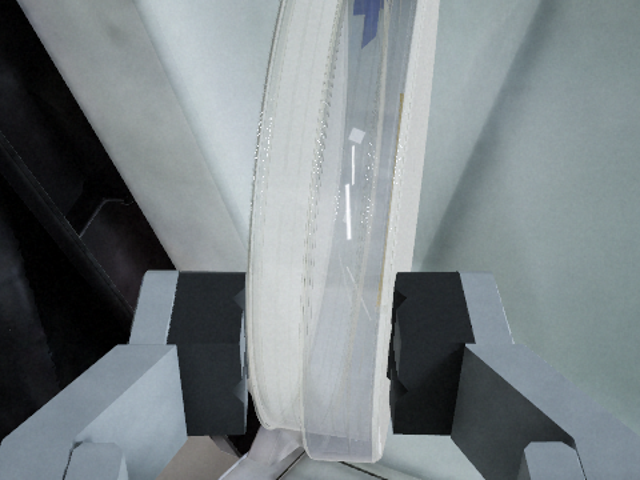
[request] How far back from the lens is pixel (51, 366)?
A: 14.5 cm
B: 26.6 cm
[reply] B
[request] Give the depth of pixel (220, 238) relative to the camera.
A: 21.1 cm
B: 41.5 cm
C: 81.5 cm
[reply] A
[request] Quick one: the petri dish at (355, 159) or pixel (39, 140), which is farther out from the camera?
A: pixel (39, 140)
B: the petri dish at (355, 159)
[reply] A
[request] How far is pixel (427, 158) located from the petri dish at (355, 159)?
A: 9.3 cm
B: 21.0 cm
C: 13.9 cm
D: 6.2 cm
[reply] B
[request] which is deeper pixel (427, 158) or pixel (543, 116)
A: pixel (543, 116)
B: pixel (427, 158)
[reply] A
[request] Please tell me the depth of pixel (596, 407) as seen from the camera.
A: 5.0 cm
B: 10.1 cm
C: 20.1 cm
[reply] B
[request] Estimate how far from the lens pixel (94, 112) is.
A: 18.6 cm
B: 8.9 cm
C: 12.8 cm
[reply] A
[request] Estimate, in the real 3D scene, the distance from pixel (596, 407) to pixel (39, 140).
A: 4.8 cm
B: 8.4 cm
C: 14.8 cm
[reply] C
